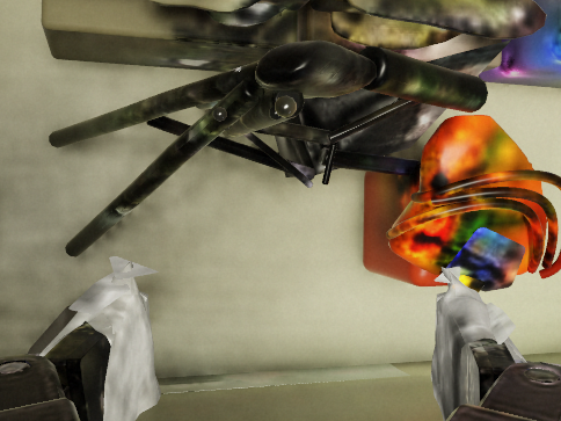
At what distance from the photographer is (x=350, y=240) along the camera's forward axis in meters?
0.463

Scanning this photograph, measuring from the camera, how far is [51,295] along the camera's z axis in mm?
416

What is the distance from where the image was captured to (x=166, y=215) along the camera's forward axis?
0.432 metres

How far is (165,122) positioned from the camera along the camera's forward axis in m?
0.335

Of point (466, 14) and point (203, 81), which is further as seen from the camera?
point (466, 14)

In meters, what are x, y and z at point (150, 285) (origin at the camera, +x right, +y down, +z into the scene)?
(-0.080, 0.046, 0.430)

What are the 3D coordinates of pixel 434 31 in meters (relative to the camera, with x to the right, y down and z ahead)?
(0.086, -0.100, 0.375)

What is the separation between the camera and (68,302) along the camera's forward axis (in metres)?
0.419

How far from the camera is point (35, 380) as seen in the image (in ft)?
0.336

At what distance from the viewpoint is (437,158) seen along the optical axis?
34.3 centimetres

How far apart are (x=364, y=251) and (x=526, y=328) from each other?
5.88 inches

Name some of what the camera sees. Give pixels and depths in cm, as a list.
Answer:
- small black tripod [413, 79]: 25.8 cm

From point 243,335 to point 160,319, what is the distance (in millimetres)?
54

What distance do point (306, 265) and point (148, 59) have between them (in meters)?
0.165

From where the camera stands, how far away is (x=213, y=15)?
1.120ft

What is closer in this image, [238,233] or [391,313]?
[238,233]

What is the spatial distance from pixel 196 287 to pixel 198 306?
1.3 centimetres

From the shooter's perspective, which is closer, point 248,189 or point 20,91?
point 20,91
